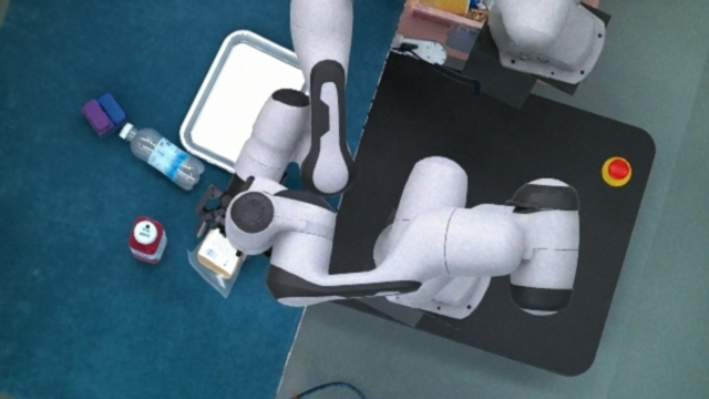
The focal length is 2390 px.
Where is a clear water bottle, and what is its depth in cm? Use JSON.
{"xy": [143, 147], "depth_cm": 442.1}
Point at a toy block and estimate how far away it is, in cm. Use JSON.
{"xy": [102, 121], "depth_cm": 441.7}
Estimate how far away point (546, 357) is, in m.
5.065
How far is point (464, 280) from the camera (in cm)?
438.7
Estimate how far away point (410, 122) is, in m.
5.133
